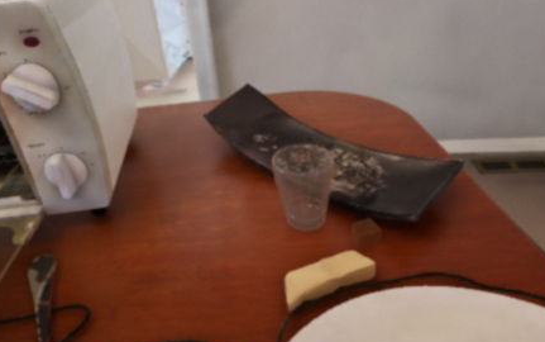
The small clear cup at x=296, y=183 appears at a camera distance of 12.5 inches.
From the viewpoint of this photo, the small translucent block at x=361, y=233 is 12.7 inches away.
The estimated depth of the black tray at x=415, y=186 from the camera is 14.1 inches.
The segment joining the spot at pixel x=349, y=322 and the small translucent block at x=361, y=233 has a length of 3.8 inches.
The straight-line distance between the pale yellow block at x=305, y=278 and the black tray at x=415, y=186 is 5.5 inches.
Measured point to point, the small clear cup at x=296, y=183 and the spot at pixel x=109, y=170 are 6.9 inches apart.
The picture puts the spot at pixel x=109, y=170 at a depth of 14.1 inches.
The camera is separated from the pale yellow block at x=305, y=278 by 11.1 inches.
